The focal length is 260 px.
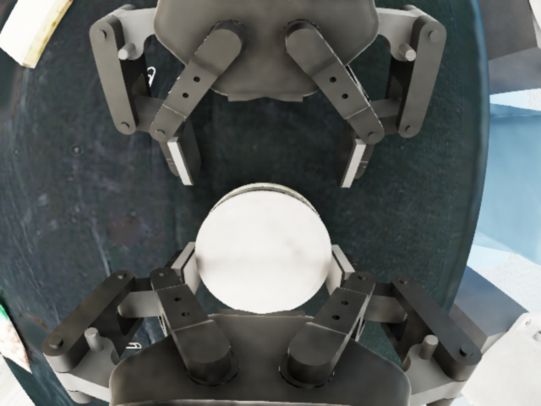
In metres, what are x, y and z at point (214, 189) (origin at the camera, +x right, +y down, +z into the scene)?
(-0.039, -0.010, 0.174)

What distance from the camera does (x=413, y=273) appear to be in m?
0.189

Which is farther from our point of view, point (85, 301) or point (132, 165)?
point (132, 165)

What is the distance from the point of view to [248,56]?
83mm

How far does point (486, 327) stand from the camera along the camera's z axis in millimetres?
234

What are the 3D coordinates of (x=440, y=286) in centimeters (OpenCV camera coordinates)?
(15.6, 7.6, 19.2)

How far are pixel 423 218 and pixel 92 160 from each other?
0.873ft

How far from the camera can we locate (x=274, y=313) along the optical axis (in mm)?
85

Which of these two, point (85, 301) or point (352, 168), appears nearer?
point (85, 301)

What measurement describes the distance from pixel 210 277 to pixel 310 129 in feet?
0.363

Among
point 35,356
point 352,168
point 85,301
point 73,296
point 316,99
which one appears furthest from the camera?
point 35,356

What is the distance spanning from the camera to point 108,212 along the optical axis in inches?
7.01

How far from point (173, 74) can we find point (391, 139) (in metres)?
0.160

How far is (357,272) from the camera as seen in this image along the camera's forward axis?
0.110 meters

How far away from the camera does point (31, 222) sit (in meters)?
0.182

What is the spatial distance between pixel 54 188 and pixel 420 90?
0.894 feet

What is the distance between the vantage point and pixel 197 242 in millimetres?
130

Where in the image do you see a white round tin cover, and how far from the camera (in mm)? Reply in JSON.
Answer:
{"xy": [282, 250], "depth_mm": 129}
